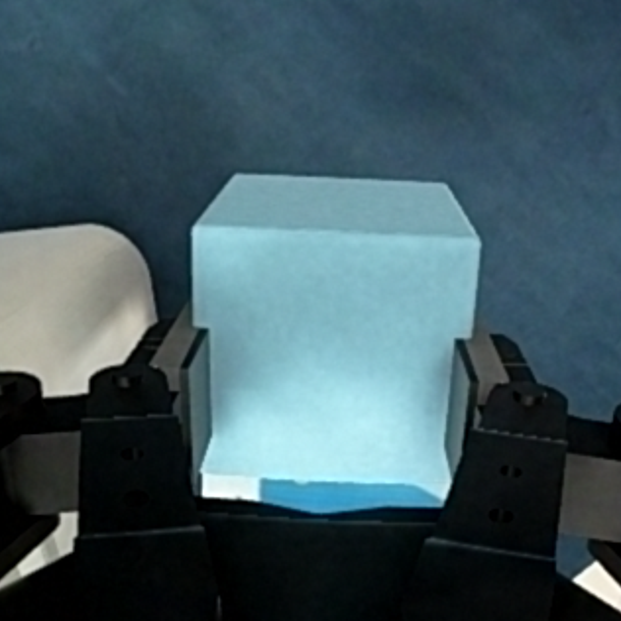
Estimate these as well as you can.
> Which lies at a shorter distance from the camera: the surface at x=325, y=388 or the surface at x=107, y=344?
surface at x=325, y=388
> Which lies at a shorter distance from the camera: the surface at x=352, y=331 or the surface at x=486, y=527?
surface at x=486, y=527
> Which lies at a shorter distance from the camera: the surface at x=221, y=270 or the surface at x=8, y=545?
surface at x=8, y=545
